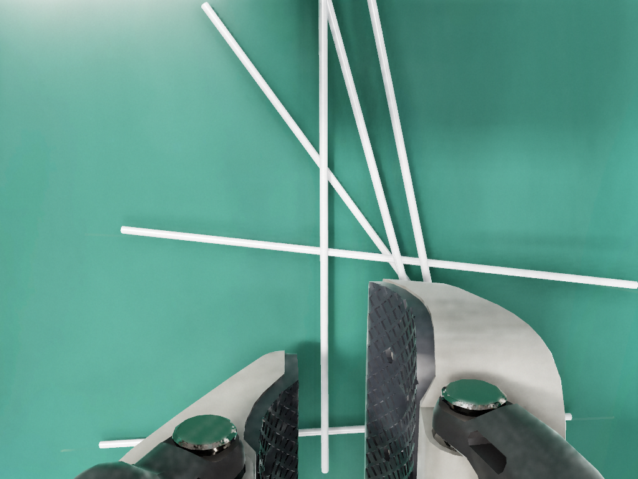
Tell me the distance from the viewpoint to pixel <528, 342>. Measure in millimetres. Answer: 89
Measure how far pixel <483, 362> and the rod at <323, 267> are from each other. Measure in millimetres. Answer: 48
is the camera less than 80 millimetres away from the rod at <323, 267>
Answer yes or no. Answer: No.
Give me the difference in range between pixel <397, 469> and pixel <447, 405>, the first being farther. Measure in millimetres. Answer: 27
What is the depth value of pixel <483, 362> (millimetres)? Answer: 88
